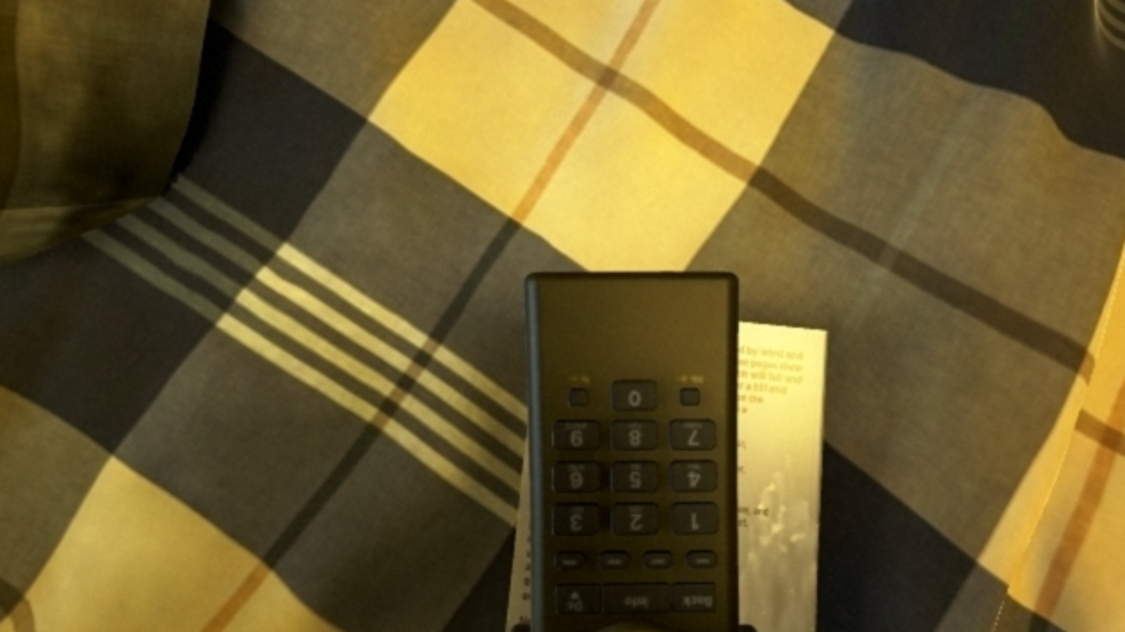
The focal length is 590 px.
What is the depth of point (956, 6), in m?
0.242
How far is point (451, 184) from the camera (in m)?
0.258
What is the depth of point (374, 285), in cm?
25.1
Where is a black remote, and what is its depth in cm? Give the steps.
Position in the image: (634, 545)
Opposite edges: (530, 523), (738, 520)
Span in the image = sqrt((738 - 530)**2 + (523 - 520)**2) = 208 px
Real span ~ 4.7 cm
Depth = focal length * real span / span in the image = 590 * 4.7 / 208 = 13.3 cm
